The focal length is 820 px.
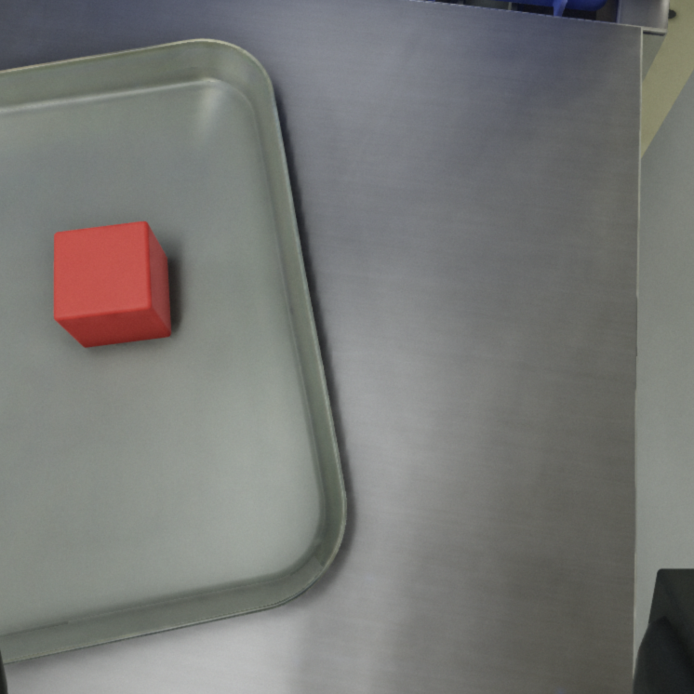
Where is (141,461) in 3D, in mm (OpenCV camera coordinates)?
(-81, 45, 329)

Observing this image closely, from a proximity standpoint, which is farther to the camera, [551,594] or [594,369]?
[594,369]

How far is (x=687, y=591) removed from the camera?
0.312ft

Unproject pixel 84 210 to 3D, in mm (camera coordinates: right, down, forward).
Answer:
(-118, -61, 364)

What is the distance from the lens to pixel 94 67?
37.4cm

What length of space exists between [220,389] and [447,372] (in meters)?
0.093

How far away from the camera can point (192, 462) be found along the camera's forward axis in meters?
0.328

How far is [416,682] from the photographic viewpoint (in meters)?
0.304

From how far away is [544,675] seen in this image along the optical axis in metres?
0.304

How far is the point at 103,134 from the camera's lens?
0.376m

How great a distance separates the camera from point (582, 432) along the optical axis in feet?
1.084

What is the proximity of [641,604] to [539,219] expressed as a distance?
0.845 m

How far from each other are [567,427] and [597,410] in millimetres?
14

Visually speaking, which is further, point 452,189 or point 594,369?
point 452,189

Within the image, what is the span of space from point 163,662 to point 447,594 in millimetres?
107

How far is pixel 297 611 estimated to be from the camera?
31.3cm

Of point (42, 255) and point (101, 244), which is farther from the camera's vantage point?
point (42, 255)
